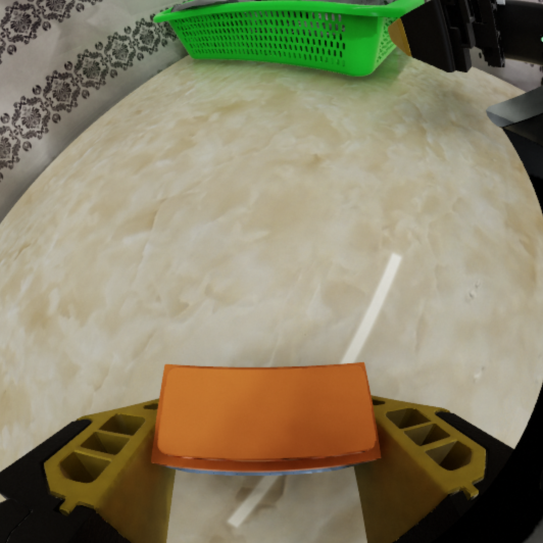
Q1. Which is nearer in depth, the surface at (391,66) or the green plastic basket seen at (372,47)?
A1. The green plastic basket seen at (372,47)

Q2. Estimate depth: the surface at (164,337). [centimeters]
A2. Around 16.1 cm

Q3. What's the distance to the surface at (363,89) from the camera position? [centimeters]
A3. Around 26.4 cm

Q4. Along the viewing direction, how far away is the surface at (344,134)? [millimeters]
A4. Around 227 mm

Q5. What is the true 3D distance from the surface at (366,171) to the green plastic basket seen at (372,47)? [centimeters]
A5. Around 17.8 cm

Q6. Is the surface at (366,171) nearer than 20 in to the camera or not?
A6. Yes

